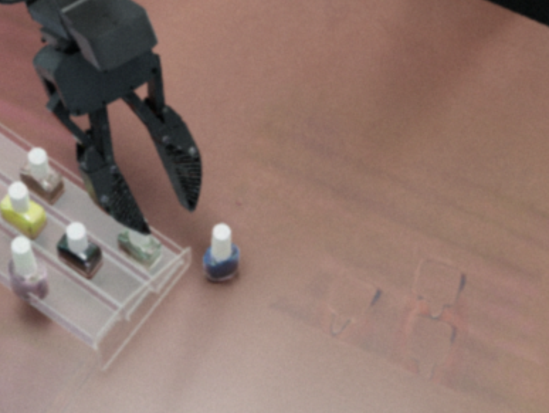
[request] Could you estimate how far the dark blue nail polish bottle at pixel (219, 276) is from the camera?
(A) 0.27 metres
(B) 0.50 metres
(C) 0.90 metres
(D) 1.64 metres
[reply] D
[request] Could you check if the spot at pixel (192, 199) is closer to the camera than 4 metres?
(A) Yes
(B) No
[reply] A
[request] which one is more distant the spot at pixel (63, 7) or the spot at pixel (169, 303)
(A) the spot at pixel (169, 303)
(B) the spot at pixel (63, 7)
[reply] A
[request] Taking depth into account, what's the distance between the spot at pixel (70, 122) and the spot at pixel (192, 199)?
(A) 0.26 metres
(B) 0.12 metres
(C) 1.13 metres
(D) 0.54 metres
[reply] B
